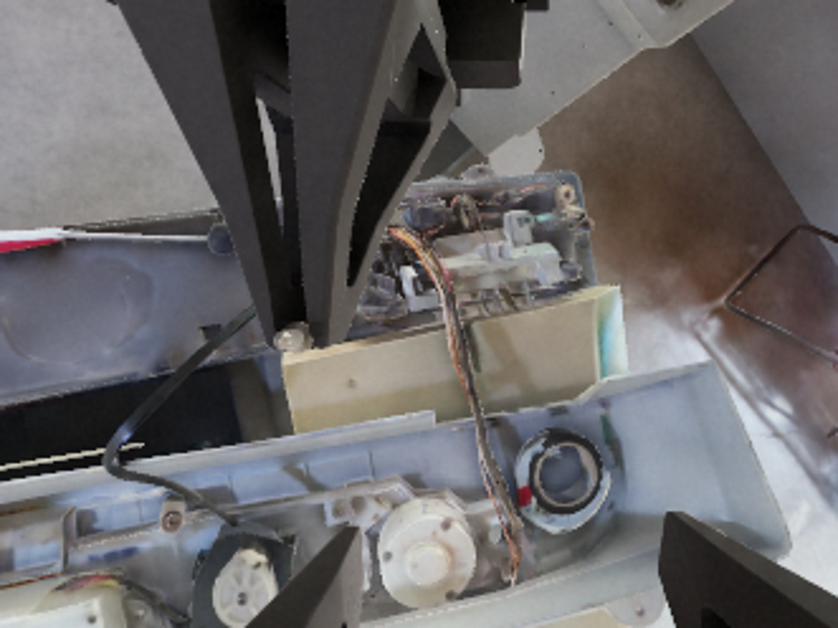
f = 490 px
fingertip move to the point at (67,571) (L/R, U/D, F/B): 22.4cm to the left / 15.4cm down / 14.6cm forward.
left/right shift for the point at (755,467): 16.1cm to the right.
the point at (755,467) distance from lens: 27.4cm.
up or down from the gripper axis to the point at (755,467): Down.
